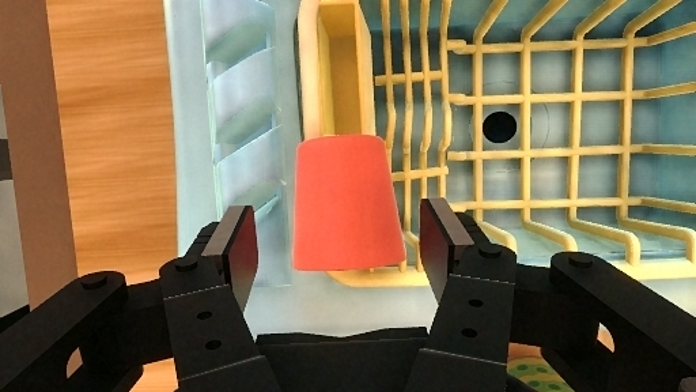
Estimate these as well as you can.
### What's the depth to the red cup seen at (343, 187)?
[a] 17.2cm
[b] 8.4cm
[a] 17.2cm

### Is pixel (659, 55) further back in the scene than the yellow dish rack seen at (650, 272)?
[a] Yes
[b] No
[a] Yes

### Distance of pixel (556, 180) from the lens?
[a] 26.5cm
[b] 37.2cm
[a] 26.5cm

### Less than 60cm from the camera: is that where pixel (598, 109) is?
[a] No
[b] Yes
[b] Yes

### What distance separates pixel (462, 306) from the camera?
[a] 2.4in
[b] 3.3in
[b] 3.3in

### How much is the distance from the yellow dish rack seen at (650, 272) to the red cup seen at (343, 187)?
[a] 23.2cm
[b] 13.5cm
[b] 13.5cm

